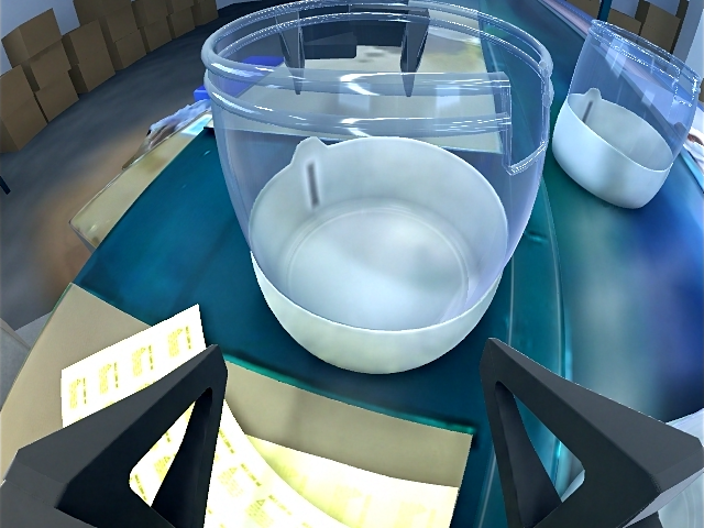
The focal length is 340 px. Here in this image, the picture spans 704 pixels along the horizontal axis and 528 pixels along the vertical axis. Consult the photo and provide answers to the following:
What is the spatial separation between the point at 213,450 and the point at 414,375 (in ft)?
0.484

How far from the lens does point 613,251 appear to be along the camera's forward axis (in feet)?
0.923

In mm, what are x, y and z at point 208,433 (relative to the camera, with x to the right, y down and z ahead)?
(-45, 53, 92)

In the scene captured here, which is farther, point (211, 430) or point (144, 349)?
point (144, 349)

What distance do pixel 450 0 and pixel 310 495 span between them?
5.223ft

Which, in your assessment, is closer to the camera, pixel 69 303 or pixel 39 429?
pixel 39 429

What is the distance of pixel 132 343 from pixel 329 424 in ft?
0.527

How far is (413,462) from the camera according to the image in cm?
17.7

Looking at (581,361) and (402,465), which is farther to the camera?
(581,361)

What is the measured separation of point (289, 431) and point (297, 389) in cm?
2.8

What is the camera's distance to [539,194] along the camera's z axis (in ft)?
1.034

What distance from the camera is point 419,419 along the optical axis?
0.196 metres

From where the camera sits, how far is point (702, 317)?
226 mm

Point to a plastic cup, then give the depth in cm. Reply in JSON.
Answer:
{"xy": [375, 155], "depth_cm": 8.9}

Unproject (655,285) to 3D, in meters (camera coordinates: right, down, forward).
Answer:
(0.309, 0.022, 0.254)

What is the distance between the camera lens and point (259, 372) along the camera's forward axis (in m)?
0.217

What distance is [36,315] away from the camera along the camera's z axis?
105.9 cm

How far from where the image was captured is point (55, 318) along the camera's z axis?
0.234 m
